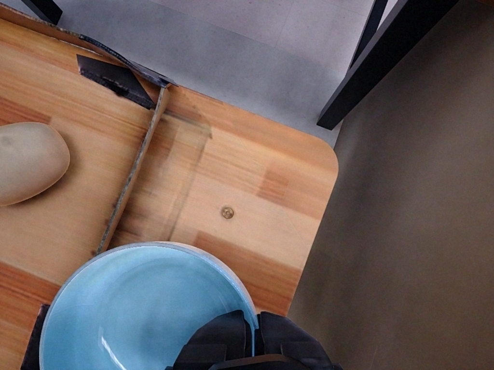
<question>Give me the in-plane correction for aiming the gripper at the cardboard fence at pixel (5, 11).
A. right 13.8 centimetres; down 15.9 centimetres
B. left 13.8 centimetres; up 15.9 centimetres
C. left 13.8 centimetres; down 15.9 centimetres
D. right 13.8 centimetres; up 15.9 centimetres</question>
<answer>B</answer>
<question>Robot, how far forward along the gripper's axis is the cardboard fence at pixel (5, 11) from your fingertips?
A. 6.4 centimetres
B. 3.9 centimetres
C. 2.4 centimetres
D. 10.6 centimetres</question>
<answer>A</answer>
